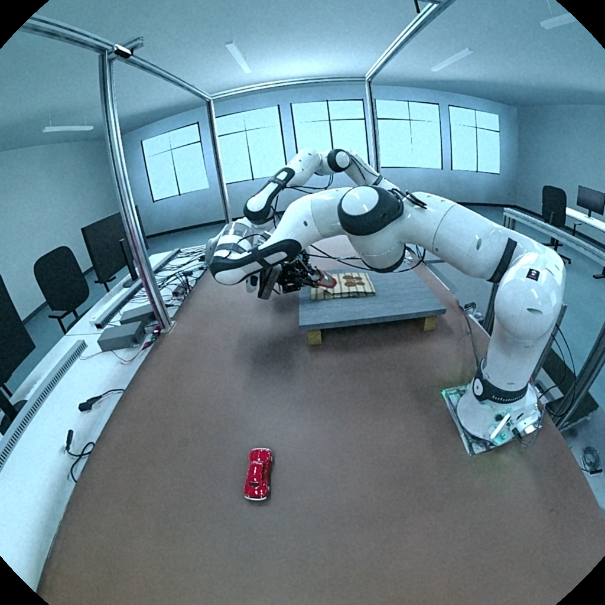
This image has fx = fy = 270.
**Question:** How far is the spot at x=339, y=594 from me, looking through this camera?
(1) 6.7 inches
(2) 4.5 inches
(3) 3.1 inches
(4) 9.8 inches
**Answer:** 4

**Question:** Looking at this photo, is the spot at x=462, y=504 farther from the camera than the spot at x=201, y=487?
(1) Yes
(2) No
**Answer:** 2

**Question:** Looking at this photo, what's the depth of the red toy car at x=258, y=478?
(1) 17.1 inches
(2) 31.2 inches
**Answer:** 1

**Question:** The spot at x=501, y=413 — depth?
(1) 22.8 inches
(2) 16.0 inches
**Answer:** 2

